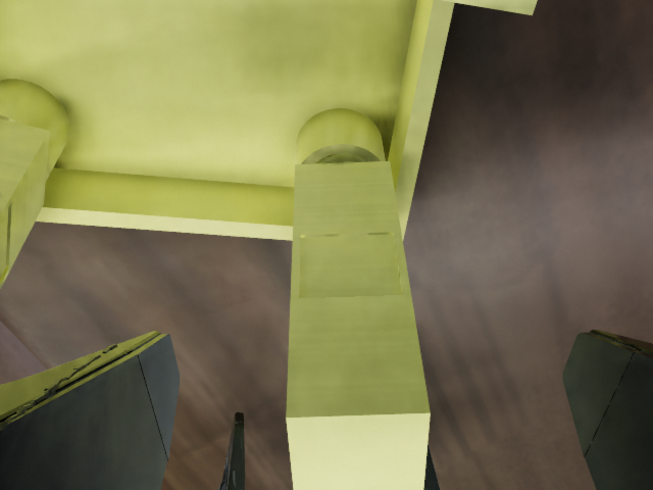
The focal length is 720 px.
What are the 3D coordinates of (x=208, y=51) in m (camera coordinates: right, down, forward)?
(-0.039, -0.065, 0.241)

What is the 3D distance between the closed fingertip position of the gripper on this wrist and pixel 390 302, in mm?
67

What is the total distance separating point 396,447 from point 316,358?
2.6cm

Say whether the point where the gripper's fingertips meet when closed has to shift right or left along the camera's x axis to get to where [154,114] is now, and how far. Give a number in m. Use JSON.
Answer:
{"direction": "left", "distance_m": 0.068}

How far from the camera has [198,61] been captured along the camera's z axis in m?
0.244

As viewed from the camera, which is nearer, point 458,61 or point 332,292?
point 332,292

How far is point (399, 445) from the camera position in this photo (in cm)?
15.5

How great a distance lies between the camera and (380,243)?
0.195m

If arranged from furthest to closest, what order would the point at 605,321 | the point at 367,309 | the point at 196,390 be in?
1. the point at 196,390
2. the point at 605,321
3. the point at 367,309

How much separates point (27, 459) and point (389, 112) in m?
0.212

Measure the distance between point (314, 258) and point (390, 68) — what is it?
8.8 cm

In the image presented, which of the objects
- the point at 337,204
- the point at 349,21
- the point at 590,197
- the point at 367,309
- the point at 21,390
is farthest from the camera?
the point at 590,197

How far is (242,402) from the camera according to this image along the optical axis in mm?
357

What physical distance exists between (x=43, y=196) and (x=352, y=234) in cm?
11.3

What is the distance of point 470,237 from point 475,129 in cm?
5.0

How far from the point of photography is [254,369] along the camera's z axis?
0.343 meters

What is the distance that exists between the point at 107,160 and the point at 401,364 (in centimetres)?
15.6

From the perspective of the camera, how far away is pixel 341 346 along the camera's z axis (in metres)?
0.164

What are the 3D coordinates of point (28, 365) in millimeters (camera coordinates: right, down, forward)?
(-140, 57, 339)

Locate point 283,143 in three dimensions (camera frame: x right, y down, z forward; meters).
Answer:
(-0.016, -0.037, 0.263)

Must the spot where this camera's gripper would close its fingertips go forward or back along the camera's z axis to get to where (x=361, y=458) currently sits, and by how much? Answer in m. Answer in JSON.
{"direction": "forward", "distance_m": 0.049}

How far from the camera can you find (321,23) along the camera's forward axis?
0.236 meters

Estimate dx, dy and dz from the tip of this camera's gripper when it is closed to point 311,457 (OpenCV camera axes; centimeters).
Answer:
(-1.0, 3.5, 4.8)

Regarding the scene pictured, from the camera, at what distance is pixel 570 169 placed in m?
0.278

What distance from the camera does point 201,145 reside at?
0.863 feet

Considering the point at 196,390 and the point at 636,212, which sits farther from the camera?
the point at 196,390
